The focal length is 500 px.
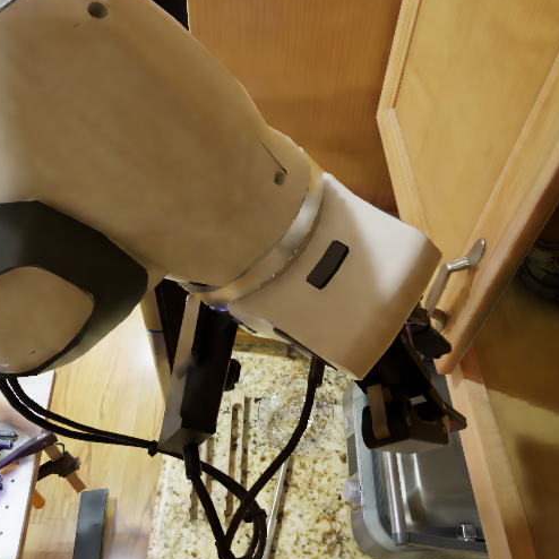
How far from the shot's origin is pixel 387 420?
0.278m

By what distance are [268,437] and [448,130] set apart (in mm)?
664

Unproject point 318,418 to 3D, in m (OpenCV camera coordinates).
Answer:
(0.076, 0.259, 0.992)

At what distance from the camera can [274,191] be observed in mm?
204

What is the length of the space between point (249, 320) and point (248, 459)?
773mm

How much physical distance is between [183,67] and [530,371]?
45.3 centimetres

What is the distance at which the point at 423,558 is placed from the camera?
83.3 cm

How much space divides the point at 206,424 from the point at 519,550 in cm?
28.6

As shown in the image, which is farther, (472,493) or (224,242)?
(472,493)

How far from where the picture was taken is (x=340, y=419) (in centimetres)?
99.2

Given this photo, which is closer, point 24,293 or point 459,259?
point 24,293

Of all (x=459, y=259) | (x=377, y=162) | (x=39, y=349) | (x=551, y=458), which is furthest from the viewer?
(x=377, y=162)

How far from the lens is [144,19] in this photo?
0.166 meters

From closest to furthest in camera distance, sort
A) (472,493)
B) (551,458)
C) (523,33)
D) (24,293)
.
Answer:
(24,293) < (523,33) < (551,458) < (472,493)

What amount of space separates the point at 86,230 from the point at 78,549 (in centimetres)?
168.5

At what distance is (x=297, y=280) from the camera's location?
0.690 feet

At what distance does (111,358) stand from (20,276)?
1.959 metres

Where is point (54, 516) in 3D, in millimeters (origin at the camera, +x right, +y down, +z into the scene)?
(-692, 725, 1711)

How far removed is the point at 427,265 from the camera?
0.195 metres

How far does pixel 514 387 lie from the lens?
0.481 metres

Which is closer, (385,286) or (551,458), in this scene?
(385,286)

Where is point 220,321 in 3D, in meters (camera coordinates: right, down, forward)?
(-0.032, 0.022, 0.285)

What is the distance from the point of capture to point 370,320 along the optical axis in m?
0.190
